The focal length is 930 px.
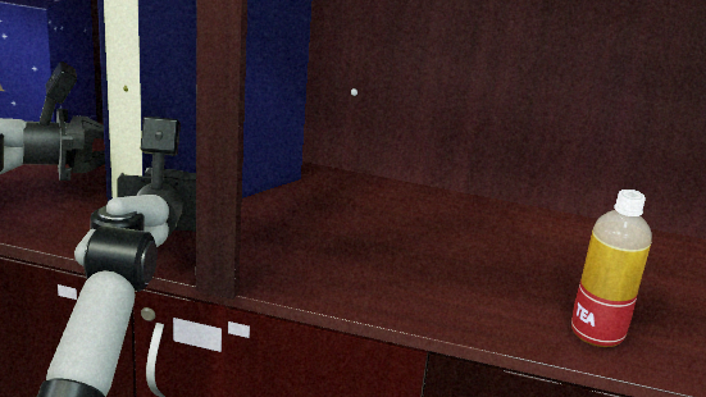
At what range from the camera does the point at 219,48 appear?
3.187 ft

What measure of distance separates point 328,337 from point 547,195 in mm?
452

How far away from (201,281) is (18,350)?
12.56 inches

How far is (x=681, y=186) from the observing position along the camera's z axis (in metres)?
1.319

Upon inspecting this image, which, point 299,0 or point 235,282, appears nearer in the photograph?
point 235,282

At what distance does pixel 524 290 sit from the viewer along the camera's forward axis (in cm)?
118.2

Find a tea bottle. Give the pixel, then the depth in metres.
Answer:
(602,288), 1.045 metres

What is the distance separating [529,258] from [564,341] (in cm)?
18.7

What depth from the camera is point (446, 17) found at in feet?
4.274

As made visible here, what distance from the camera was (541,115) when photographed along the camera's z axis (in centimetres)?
132.8

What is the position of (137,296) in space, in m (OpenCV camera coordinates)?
(-0.266, 0.121, 1.157)

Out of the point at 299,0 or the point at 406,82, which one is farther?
the point at 406,82

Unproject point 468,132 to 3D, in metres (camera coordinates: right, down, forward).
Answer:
(0.170, -0.097, 1.369)

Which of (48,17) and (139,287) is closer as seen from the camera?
(139,287)

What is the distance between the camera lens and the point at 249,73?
1254mm

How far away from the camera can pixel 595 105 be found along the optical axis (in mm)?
1301

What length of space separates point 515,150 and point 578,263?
20.3 cm

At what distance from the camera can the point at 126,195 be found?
1.132 m
